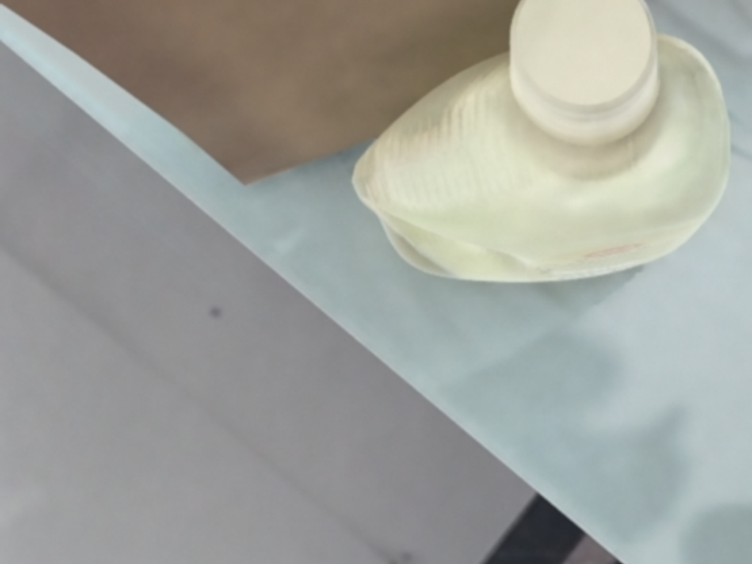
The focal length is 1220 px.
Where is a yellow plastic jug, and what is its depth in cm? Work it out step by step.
Location: (602, 210)
Endpoints: (355, 187), (730, 142)
Size in the image = √((730 - 355)² + (187 - 142)²) = 378 px
Physical size ≈ 16.0 cm
Distance = focal length × physical size / size in the image = 1220 × 16.0 / 378 = 51.6 cm
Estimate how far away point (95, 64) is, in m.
0.45
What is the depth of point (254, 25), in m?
0.46
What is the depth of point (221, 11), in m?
0.44
